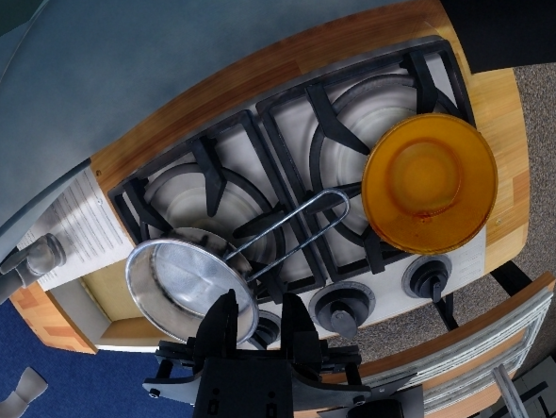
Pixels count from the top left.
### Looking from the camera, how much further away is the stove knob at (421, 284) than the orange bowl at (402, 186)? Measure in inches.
By about 1.1 inches.

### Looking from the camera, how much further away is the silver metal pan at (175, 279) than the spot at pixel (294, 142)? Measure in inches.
By about 1.0 inches.

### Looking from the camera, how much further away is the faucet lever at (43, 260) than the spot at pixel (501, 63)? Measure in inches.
By about 3.6 inches.

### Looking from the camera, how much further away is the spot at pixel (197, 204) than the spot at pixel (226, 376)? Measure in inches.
By about 4.1 inches.

